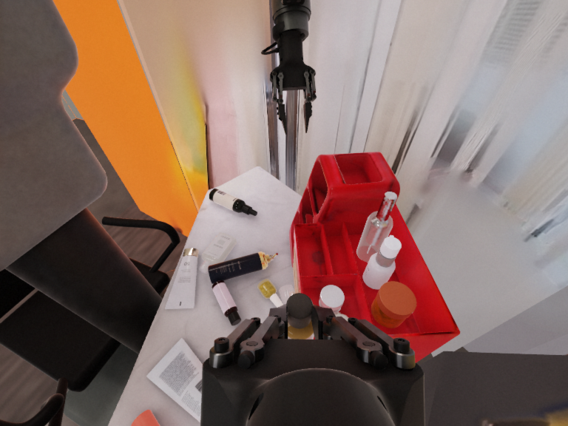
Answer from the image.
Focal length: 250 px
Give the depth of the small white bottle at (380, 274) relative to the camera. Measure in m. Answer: 0.375
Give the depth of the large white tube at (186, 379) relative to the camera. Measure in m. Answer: 0.429
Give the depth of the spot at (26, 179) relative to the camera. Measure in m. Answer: 0.291
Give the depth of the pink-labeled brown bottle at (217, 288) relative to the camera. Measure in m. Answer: 0.541
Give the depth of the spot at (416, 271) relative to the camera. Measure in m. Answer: 0.364
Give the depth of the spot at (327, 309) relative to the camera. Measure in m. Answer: 0.184
